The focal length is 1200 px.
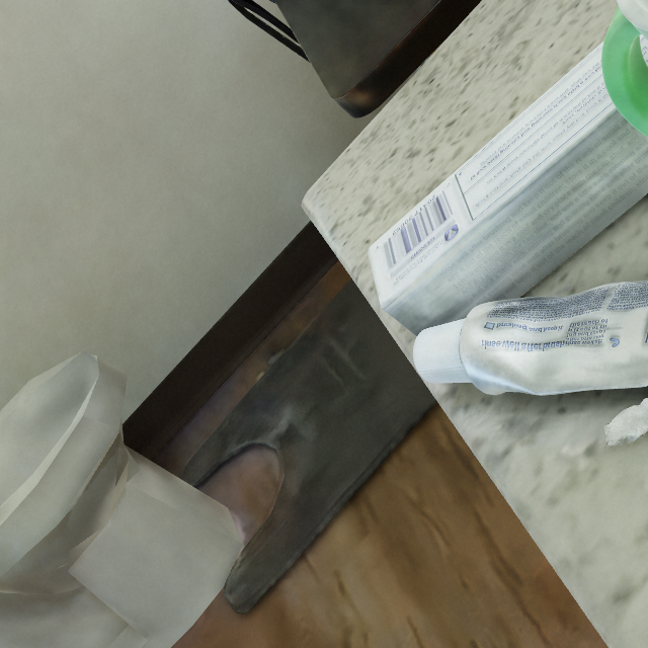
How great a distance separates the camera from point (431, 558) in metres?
1.68

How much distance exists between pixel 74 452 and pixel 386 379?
534 millimetres

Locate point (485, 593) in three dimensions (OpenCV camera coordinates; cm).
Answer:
(21.1, 35.2, 156.1)

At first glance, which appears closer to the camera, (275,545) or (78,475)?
(78,475)

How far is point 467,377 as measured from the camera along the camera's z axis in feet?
1.07

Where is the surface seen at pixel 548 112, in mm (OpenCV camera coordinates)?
(64, -60, 342)

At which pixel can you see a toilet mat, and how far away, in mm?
[379,401], 1996 mm

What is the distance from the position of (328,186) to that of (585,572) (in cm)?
26.3

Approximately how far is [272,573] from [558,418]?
166.5cm

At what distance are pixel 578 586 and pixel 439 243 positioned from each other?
113mm

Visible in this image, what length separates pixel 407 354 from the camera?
381mm

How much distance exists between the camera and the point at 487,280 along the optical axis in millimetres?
346

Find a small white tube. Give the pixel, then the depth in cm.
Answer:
(608, 333), 29.6 cm

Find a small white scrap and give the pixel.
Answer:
(631,417)

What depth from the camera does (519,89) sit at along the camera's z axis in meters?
0.43

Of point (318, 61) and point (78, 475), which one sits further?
point (78, 475)

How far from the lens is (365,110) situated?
2.251ft

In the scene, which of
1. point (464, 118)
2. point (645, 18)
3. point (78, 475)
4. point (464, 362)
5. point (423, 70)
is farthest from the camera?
point (78, 475)

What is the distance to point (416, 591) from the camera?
166.2cm

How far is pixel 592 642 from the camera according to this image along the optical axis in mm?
1385
